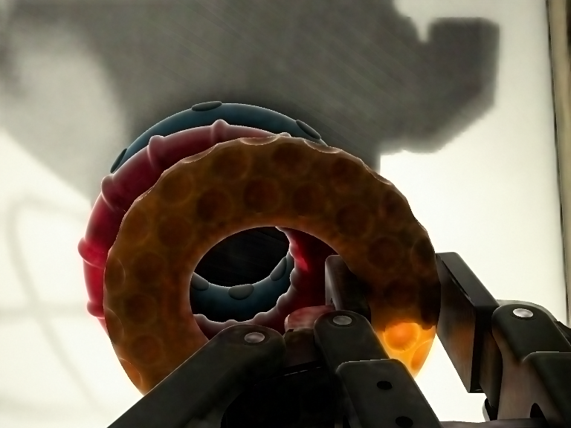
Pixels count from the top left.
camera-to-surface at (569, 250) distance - 24 cm.
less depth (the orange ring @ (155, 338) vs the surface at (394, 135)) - The orange ring @ (155, 338).
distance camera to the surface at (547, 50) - 23 cm.
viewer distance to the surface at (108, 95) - 23 cm.
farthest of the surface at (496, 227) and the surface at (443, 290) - The surface at (496, 227).
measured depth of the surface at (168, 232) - 15 cm.
